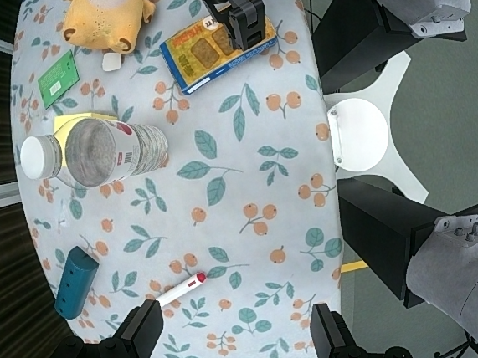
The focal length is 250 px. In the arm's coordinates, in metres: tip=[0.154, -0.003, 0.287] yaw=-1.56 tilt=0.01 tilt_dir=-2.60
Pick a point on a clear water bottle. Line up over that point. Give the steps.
Clear water bottle: pixel (116, 146)
Where the gripper would land: (244, 210)
Offset right in the picture ~ -0.108 m
Offset up in the picture ~ 0.094 m
Picture right, in the arm's axes = (cos(yaw), sin(yaw)) = (cos(-1.56), sin(-1.56)) = (0.011, -1.000)
Picture up, in the arm's axes = (-sin(yaw), cos(yaw)) = (1.000, 0.011)
Move = offset right * picture right + offset up * picture up = -0.108 * (0.011, -1.000) + 0.094 * (1.000, 0.011) = (0.093, 0.109) m
Target = tip + move = (0.154, -0.003) + (0.093, 0.109) = (0.247, 0.106) m
Length of the move = sqrt(0.093**2 + 0.109**2) = 0.143 m
Lined up already (within 0.02 m)? 0.143 >= 0.02, so no
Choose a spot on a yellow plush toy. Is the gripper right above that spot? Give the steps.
Yellow plush toy: pixel (110, 23)
Where the gripper would land: (244, 210)
Offset right in the picture ~ -0.174 m
Offset up in the picture ~ 0.258 m
Picture right, in the arm's axes = (cos(yaw), sin(yaw)) = (cos(-1.56), sin(-1.56)) = (0.011, -1.000)
Picture up, in the arm's axes = (-sin(yaw), cos(yaw)) = (1.000, 0.011)
Move = offset right * picture right + offset up * picture up = -0.174 * (0.011, -1.000) + 0.258 * (1.000, 0.011) = (0.256, 0.177) m
Target = tip + move = (0.154, -0.003) + (0.256, 0.177) = (0.410, 0.174) m
Length of the move = sqrt(0.256**2 + 0.177**2) = 0.311 m
Lined up (within 0.02 m)? 0.311 >= 0.02, so no
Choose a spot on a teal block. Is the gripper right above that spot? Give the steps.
Teal block: pixel (72, 278)
Where the gripper would land: (244, 210)
Offset right in the picture ~ -0.299 m
Offset up in the picture ~ -0.126 m
Picture right, in the arm's axes = (cos(yaw), sin(yaw)) = (cos(-1.56), sin(-1.56)) = (0.011, -1.000)
Picture up, in the arm's axes = (-sin(yaw), cos(yaw)) = (1.000, 0.011)
Move = offset right * picture right + offset up * picture up = -0.299 * (0.011, -1.000) + (-0.126) * (1.000, 0.011) = (-0.129, 0.298) m
Target = tip + move = (0.154, -0.003) + (-0.129, 0.298) = (0.025, 0.295) m
Length of the move = sqrt((-0.129)**2 + 0.298**2) = 0.325 m
Lined up (within 0.02 m)? 0.325 >= 0.02, so no
